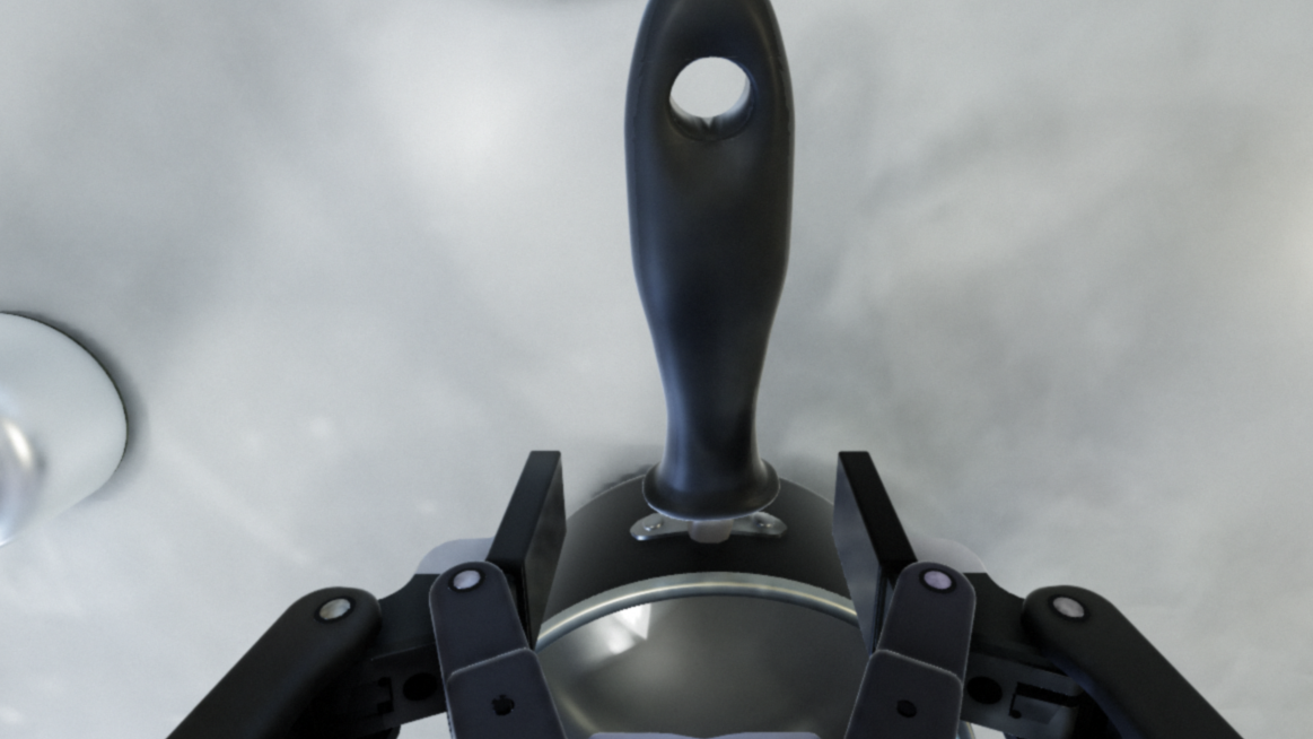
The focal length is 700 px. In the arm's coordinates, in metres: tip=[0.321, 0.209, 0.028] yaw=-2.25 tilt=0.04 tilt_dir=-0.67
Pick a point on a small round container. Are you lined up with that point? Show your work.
Small round container: at (23, 402)
Where the gripper would land: (697, 455)
Offset right in the picture ~ -0.227 m
Offset up in the picture ~ -0.011 m, after correcting for the viewing angle (in raw pixels, the point is above the landing spot)
Picture right, in the arm's axes = (cos(yaw), sin(yaw)) = (cos(-2.25), sin(-2.25)) = (-0.628, -0.778)
Picture up, in the arm's axes = (-sin(yaw), cos(yaw)) = (0.778, -0.628)
Move = offset right * picture right + offset up * picture up = -0.227 * (-0.628, -0.778) + (-0.011) * (0.778, -0.628) = (0.134, 0.184) m
Target = tip + move = (0.321, 0.209) + (0.134, 0.184) = (0.455, 0.393) m
Length of the move = sqrt(0.134**2 + 0.184**2) = 0.228 m
Lined up (within 0.02 m)? 0.228 >= 0.02, so no
